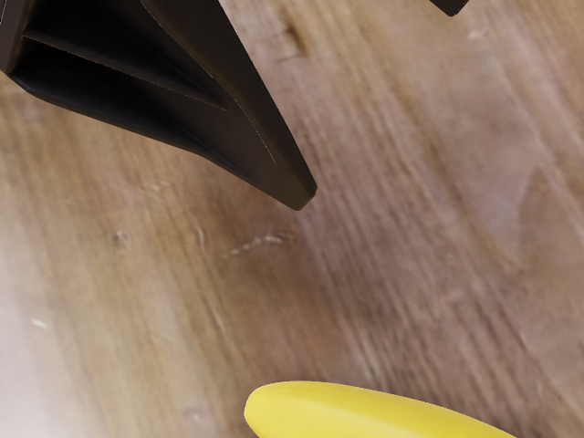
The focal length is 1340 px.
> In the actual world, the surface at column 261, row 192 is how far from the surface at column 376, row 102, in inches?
Approximately 2.0 inches
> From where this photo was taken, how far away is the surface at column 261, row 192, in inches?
Approximately 17.0 inches
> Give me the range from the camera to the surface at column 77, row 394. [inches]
Approximately 15.7 inches
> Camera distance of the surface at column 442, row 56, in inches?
Approximately 17.9 inches
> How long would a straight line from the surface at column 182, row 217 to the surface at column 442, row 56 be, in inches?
Approximately 4.1 inches
